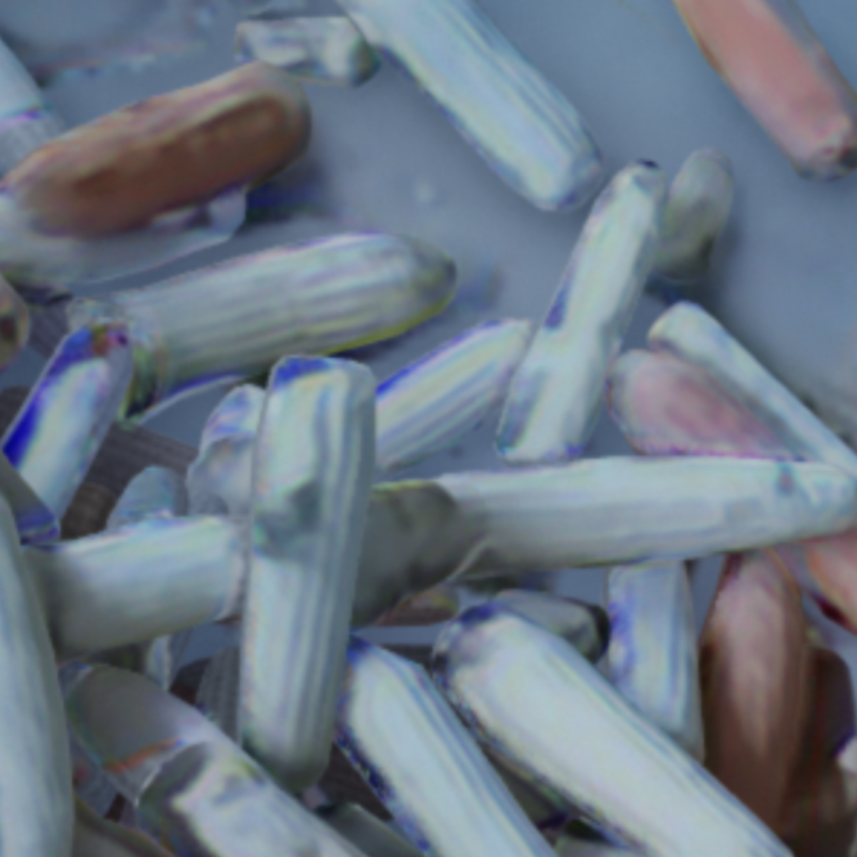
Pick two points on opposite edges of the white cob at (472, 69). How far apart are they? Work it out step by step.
Actual size ≈ 4.2 cm
Edges: (436, 105), (505, 37)
Size in pixels = √((505 − 436)² + (105 − 37)²) = 97 px
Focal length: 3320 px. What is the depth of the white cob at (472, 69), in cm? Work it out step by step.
Depth = focal length × actual size / size in pixels = 3320 × 4.2 / 97 = 143.8 cm
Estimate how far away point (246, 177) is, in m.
1.41
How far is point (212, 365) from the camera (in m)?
1.36
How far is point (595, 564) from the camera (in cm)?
129.7
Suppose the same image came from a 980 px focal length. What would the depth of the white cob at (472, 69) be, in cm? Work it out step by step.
Depth = focal length × actual size / size in pixels = 980 × 4.2 / 97 = 42.4 cm
